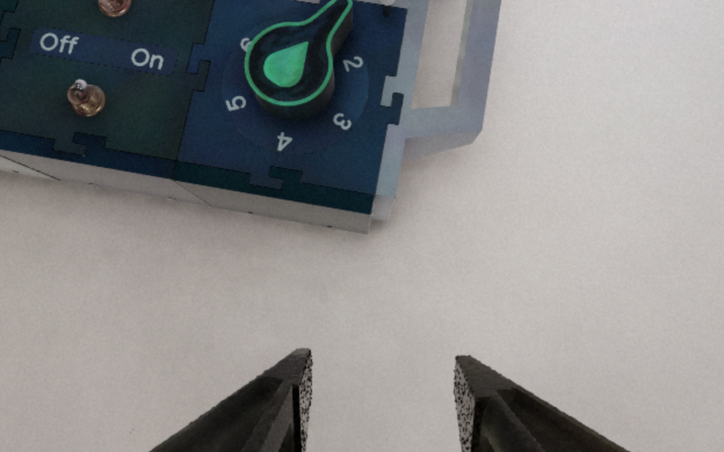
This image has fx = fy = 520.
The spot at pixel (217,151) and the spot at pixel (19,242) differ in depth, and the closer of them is the spot at pixel (217,151).
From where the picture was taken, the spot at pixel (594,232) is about 33.6 cm away.
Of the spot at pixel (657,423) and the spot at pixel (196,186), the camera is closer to the spot at pixel (196,186).
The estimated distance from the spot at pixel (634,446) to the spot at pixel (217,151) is 29.7 cm.
